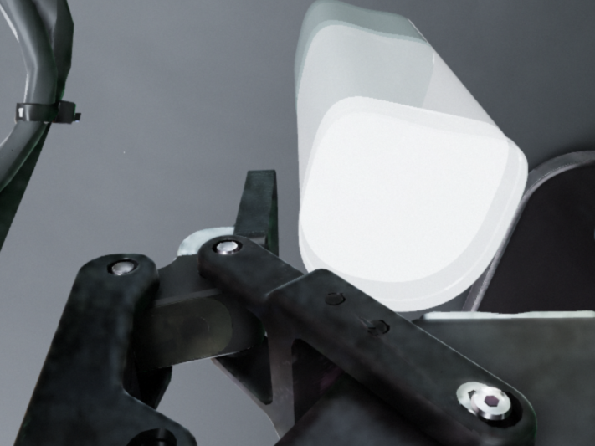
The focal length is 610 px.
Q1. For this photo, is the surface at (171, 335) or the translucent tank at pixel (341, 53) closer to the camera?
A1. The surface at (171, 335)

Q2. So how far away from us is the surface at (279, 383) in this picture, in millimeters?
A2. 103 mm

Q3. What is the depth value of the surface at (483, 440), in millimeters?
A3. 70 mm

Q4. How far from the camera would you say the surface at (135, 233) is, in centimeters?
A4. 46.7 cm

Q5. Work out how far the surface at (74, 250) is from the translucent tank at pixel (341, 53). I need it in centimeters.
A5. 29.9 cm

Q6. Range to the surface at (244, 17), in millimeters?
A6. 389 mm

